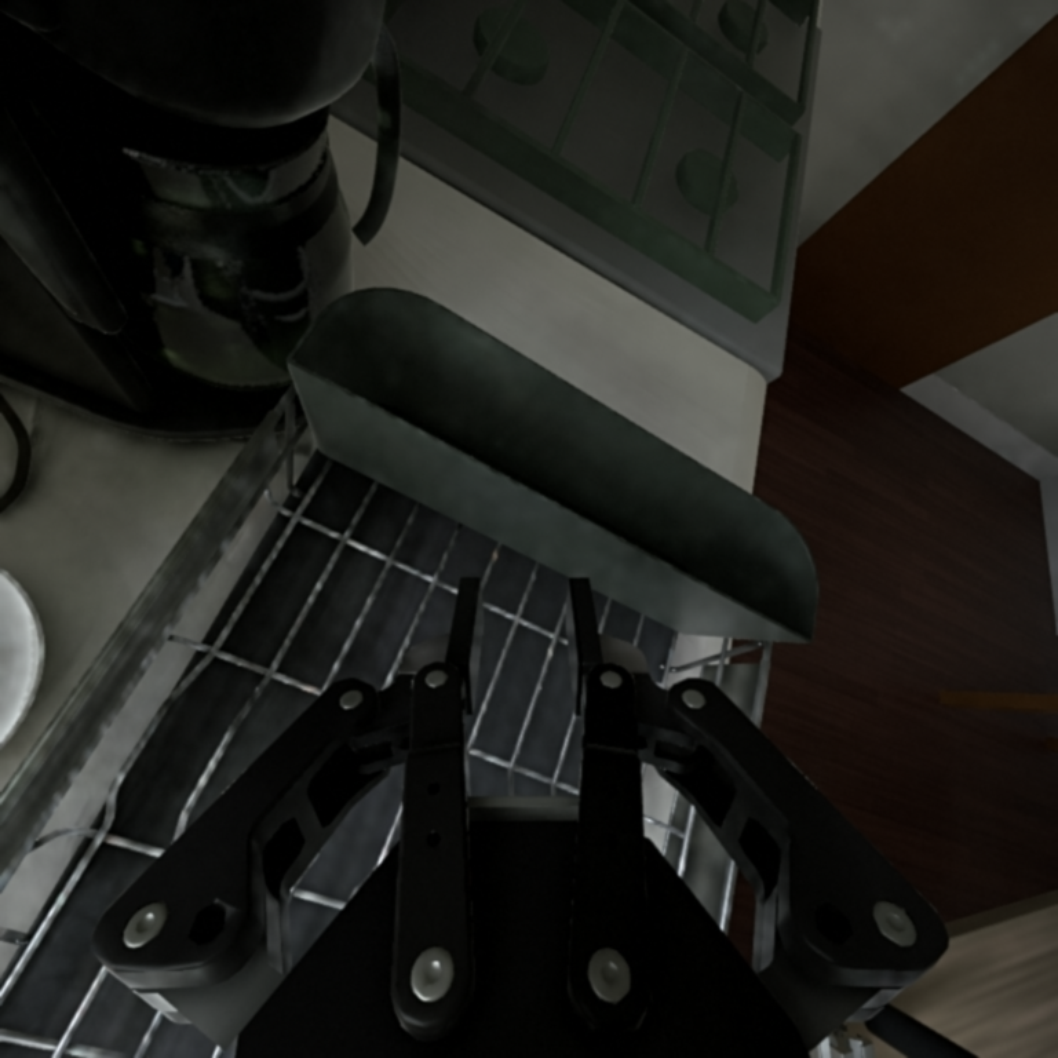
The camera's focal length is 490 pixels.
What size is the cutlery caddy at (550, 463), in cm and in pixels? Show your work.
Physical size ≈ 32.0 cm
Endpoints: (301, 338), (818, 597)
Apparent size = √((818 − 301)² + (597 − 338)²) = 578 px
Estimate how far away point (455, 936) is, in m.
0.07
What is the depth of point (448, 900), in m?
0.08
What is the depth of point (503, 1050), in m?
0.07
